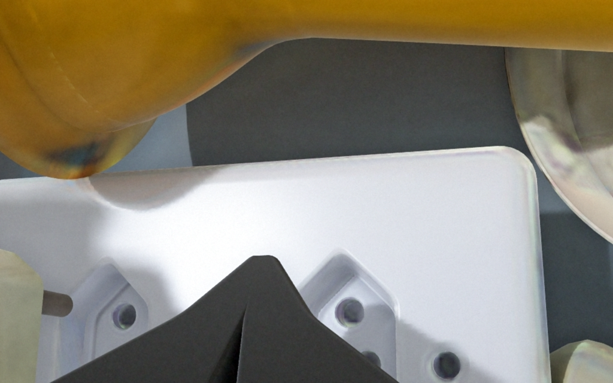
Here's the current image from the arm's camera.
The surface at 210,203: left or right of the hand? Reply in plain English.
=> In the photo, the surface at 210,203 is found to the left of the gripper.
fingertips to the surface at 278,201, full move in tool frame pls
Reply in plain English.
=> The hand-frame displacement from the fingertips to the surface at 278,201 is 0.1 centimetres right, 0.3 centimetres up and 2.4 centimetres forward.
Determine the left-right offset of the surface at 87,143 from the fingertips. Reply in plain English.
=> Compared with the fingertips, the surface at 87,143 sits off to the side by 3.6 centimetres left.
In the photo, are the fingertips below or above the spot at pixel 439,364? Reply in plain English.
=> In the photo, the fingertips are above the spot at pixel 439,364.
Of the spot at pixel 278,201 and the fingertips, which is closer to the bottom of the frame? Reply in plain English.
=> The fingertips are nearer the bottom of the frame than the spot at pixel 278,201.
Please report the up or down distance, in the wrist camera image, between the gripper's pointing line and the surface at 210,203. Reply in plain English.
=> In the end effector frame, the vertical misalignment between the approach axis and the surface at 210,203 is 0.1 centimetres up.
